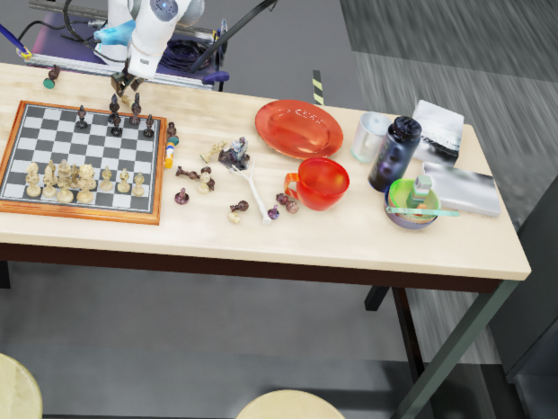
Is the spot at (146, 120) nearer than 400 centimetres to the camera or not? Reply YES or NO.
YES.
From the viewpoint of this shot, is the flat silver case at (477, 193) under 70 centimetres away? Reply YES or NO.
NO.
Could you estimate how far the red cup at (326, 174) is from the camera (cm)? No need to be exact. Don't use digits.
One hundred seventy-six centimetres.
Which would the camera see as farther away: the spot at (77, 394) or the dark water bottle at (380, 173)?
The spot at (77, 394).
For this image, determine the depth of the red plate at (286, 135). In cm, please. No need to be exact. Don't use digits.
One hundred eighty-eight centimetres.
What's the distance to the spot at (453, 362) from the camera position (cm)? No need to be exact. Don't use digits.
Two hundred eight centimetres.
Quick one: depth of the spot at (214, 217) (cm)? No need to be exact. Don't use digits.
One hundred sixty-two centimetres.
